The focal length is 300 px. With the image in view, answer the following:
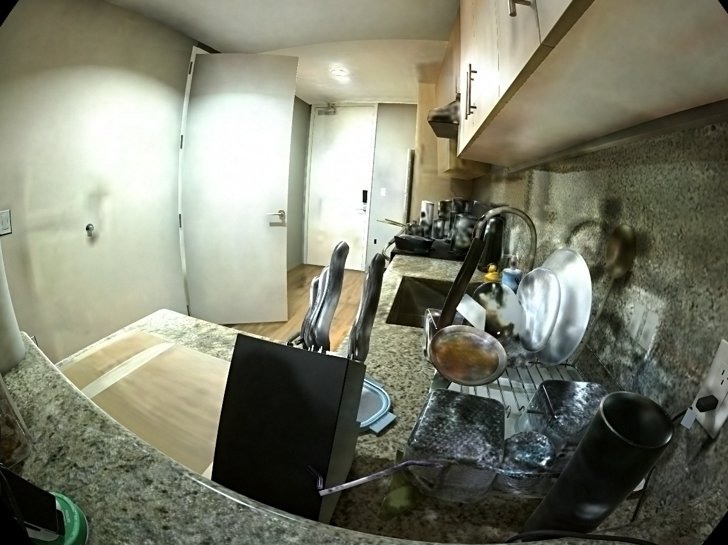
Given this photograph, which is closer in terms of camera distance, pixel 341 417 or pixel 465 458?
pixel 341 417

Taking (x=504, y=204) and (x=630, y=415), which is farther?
(x=504, y=204)

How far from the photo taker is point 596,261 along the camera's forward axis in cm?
57.7

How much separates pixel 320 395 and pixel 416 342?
51.2 centimetres

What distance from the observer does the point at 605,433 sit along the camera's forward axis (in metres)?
0.167

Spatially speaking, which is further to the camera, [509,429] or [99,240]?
[99,240]

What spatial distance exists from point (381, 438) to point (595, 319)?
0.501 meters

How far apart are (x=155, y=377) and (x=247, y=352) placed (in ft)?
1.101

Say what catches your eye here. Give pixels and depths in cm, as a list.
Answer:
- knife (364, 333): 31.6 cm
- black container (585, 499): 16.5 cm

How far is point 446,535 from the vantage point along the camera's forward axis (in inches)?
10.09

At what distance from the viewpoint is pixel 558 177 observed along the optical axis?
81.5 cm

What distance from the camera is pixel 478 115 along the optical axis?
756 millimetres

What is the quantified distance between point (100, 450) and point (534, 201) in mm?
1390

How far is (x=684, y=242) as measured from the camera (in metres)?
0.276

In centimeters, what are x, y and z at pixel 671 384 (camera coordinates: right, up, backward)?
(47.1, -17.9, -26.5)

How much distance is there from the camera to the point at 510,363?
2.036ft

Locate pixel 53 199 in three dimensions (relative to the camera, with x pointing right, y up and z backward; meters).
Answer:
(-1.716, 0.381, -0.989)

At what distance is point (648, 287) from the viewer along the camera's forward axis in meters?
0.369
